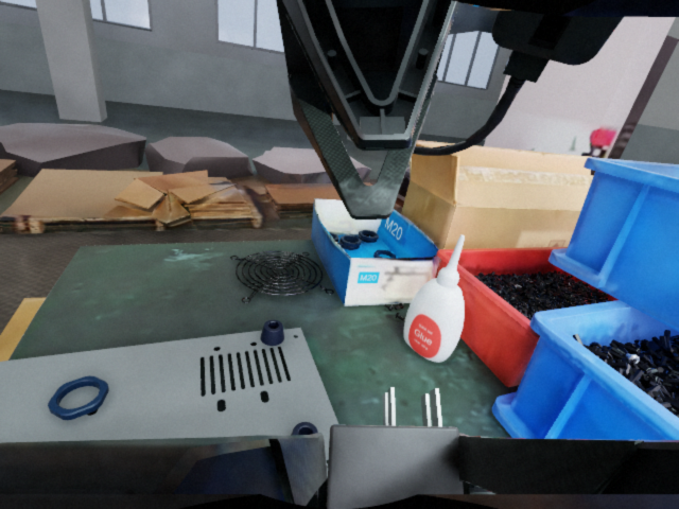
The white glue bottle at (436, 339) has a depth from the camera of 26.9 cm.
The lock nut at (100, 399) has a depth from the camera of 19.6 cm.
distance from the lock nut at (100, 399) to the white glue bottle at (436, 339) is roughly 22.4 cm
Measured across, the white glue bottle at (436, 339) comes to 4.5 cm.
